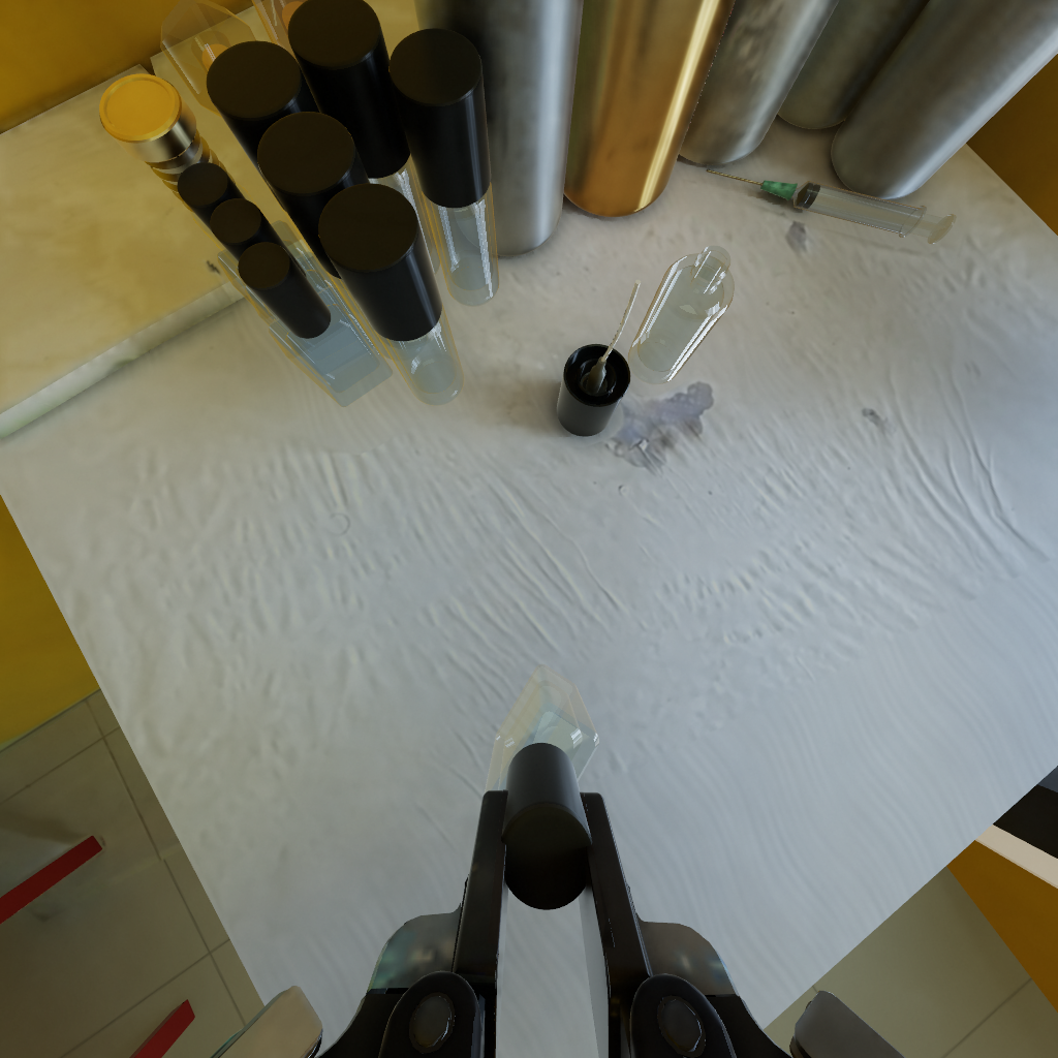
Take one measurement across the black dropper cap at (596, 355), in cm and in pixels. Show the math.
True size: about 2.6 cm
Opposite edges: (574, 351), (627, 361)
Size in pixels = sqrt((627 - 574)^2 + (361 - 351)^2) = 54 px
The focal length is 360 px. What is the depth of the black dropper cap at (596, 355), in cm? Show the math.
Depth = focal length * true size / size in pixels = 360 * 2.6 / 54 = 17.3 cm
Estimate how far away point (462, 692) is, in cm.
18.6
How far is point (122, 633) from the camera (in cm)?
18.7
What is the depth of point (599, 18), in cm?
14.6
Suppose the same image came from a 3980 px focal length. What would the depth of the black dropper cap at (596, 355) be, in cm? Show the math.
Depth = focal length * true size / size in pixels = 3980 * 2.6 / 54 = 191.6 cm
